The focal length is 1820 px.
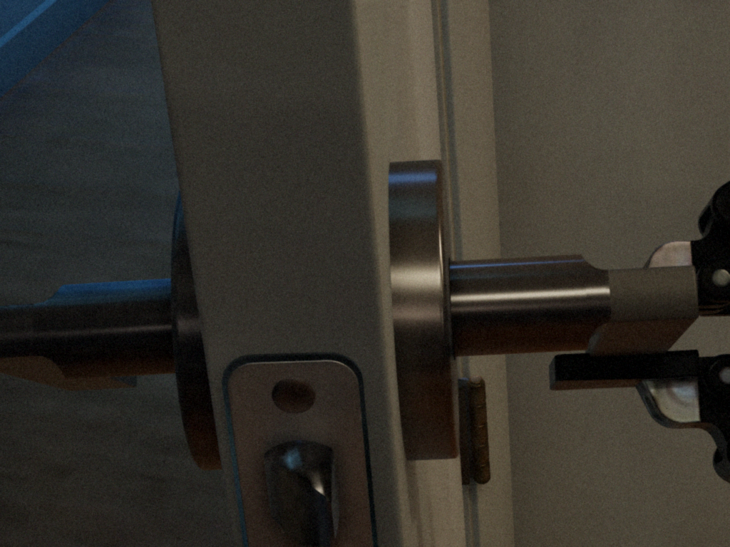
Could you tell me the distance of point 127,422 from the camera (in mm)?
2009

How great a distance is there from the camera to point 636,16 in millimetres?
1204

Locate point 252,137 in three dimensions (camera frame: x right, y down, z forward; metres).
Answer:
(-0.020, -0.024, 0.318)

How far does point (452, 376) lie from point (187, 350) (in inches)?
2.18

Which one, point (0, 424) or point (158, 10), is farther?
point (0, 424)

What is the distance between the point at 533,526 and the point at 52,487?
0.651 meters

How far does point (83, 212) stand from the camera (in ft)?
7.986

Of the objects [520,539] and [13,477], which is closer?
[520,539]

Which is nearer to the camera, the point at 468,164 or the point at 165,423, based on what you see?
the point at 468,164

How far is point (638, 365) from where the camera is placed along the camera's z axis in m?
0.477

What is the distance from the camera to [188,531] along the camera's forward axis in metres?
1.838

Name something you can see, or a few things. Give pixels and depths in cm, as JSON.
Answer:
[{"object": "door", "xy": [326, 300], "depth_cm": 33.4}]

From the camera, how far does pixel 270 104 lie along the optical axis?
31.4cm

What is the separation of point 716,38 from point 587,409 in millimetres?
328

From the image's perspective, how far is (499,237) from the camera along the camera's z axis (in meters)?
1.331

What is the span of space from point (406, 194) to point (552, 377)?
0.388 ft

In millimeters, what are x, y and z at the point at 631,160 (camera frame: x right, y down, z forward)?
(185, -78, 1261)

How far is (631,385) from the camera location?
49.3cm
